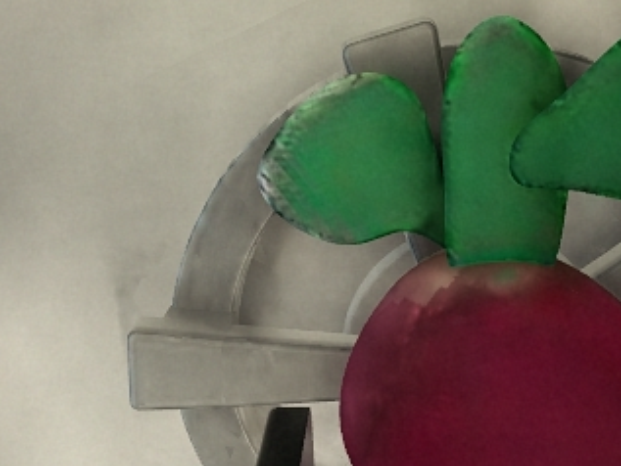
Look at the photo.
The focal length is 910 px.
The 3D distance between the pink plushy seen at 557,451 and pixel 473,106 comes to 6 cm.
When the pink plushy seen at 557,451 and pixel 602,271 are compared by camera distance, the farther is pixel 602,271.
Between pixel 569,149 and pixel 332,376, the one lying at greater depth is pixel 332,376.
